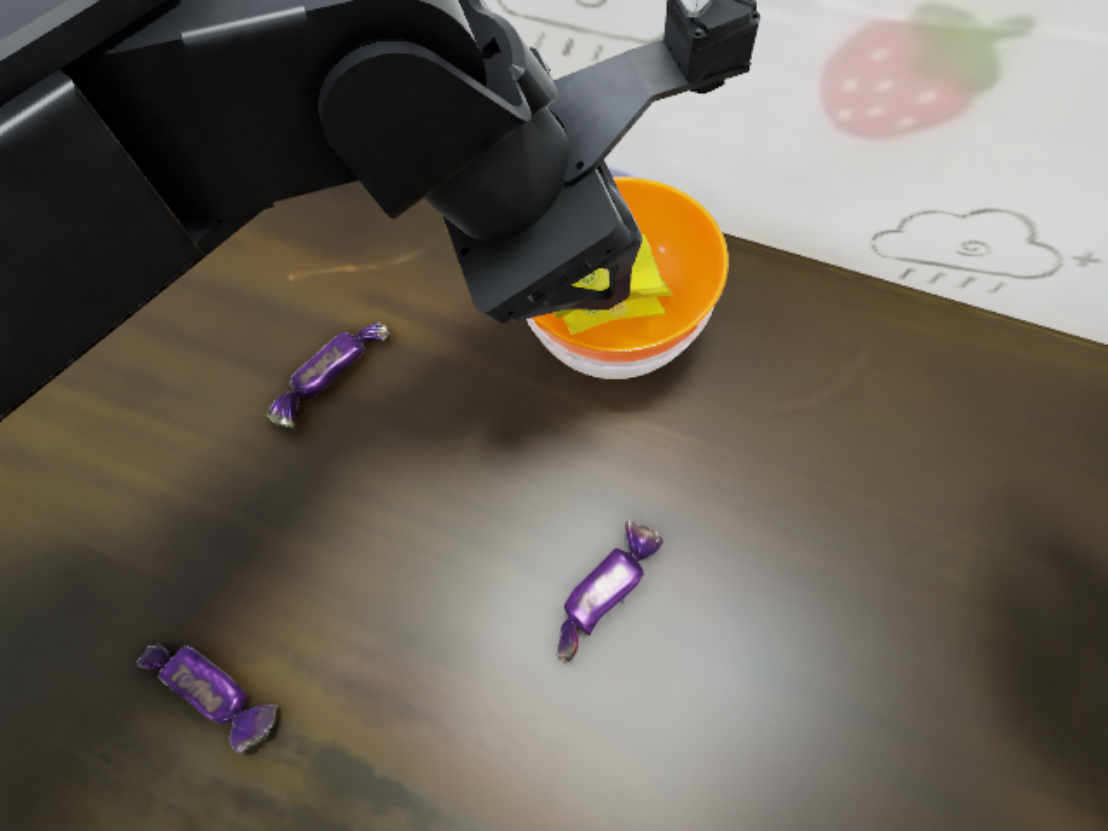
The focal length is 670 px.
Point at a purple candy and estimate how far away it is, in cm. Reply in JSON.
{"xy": [605, 587], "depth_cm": 36.8}
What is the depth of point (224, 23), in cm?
16.0
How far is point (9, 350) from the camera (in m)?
0.172
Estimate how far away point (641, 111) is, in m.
0.244
